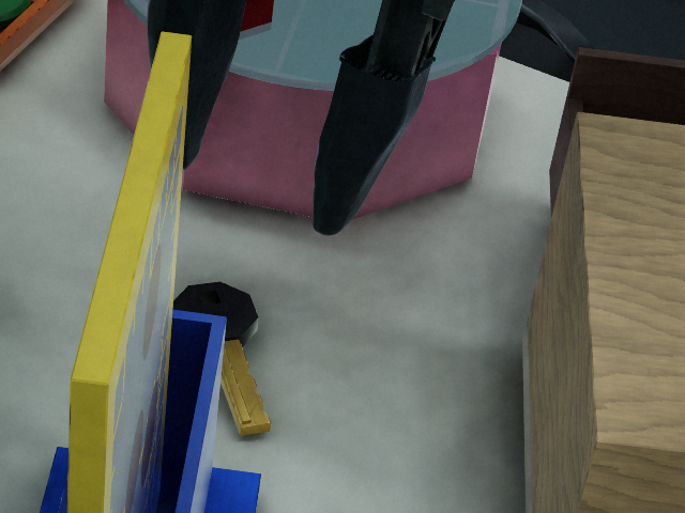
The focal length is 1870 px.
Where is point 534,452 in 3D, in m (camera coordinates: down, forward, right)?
(0.048, 0.459, 0.047)

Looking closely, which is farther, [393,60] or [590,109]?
[590,109]

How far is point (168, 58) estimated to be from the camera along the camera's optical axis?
35.4 centimetres

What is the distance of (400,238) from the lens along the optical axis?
53.8cm

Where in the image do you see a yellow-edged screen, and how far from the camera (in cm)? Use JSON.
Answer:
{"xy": [122, 373], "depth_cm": 30.8}

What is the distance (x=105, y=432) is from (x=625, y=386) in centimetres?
13.3

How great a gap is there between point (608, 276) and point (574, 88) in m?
0.125

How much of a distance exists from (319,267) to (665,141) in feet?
0.375

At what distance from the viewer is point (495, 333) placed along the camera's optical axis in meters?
0.511

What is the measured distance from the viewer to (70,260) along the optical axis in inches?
20.28

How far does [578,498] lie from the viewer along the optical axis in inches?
15.24

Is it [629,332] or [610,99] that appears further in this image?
[610,99]

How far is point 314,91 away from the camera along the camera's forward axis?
511 mm

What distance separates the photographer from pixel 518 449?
1.573ft

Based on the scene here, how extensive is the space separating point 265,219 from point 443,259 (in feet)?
0.171

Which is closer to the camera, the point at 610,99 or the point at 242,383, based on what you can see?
the point at 242,383

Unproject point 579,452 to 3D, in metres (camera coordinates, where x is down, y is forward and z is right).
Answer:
(0.041, 0.393, 0.050)

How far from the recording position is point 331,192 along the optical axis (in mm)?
460
